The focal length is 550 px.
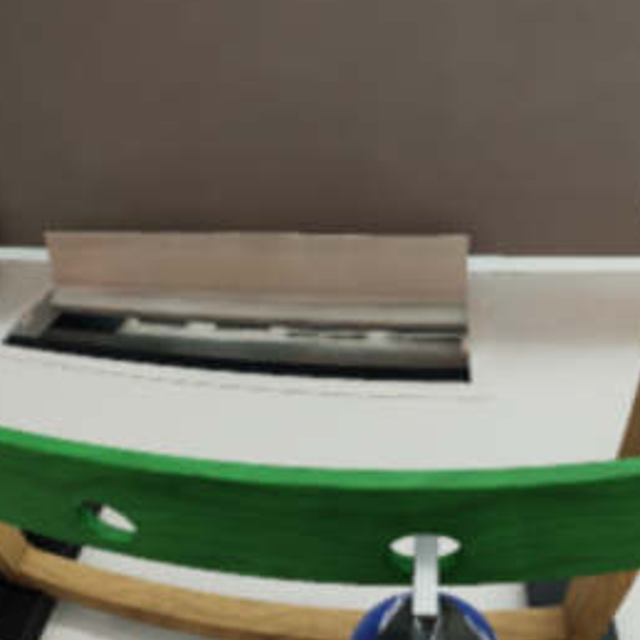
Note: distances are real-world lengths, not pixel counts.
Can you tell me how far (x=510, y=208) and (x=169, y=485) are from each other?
0.367 metres

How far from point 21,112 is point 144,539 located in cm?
46.8

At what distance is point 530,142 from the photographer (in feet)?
1.185

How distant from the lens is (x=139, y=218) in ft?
1.532

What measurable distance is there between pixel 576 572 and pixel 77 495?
0.095 m

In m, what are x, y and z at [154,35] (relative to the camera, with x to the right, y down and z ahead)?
(-0.136, -0.211, 0.372)

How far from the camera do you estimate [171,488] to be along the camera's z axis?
0.291 feet

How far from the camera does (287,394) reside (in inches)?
13.35

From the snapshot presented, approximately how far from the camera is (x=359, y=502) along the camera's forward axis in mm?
83

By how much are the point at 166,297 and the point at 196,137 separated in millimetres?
134

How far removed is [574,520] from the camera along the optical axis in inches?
3.15

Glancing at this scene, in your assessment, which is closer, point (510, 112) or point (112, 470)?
point (112, 470)

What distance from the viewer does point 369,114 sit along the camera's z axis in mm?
376

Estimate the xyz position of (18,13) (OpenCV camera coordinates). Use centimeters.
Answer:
(-27.7, -24.8, 38.0)

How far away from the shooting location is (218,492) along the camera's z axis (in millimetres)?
87

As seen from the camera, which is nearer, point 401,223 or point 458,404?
point 458,404

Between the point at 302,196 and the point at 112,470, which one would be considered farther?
the point at 302,196
